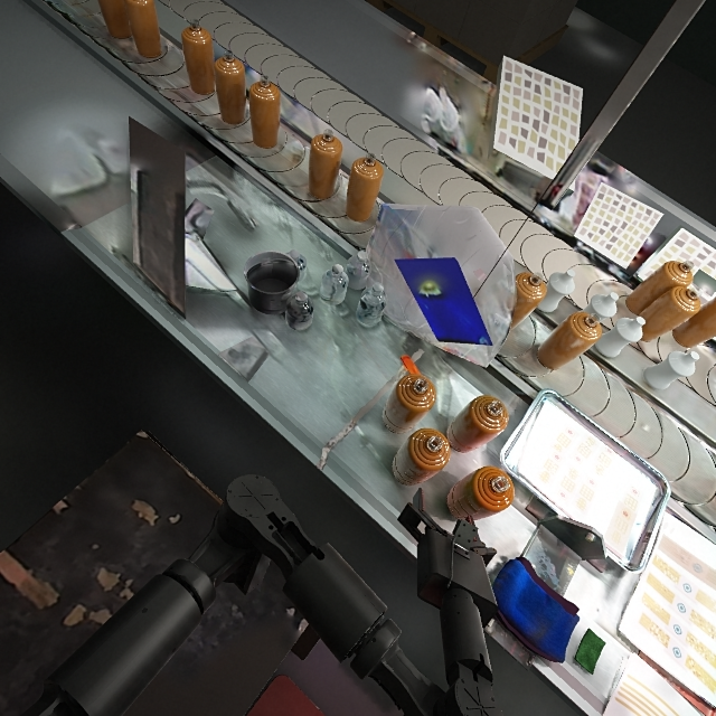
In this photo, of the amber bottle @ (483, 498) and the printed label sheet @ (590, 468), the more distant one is the printed label sheet.
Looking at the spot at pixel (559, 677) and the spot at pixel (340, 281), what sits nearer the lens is the spot at pixel (559, 677).
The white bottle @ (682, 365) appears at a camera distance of 43.3 inches.
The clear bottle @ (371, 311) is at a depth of 43.0 inches.
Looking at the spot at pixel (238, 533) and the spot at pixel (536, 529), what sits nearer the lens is the spot at pixel (238, 533).
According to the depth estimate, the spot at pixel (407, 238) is 42.7 inches from the camera.
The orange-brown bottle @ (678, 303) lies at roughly 44.5 inches from the camera.
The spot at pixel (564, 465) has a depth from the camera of 39.6 inches.
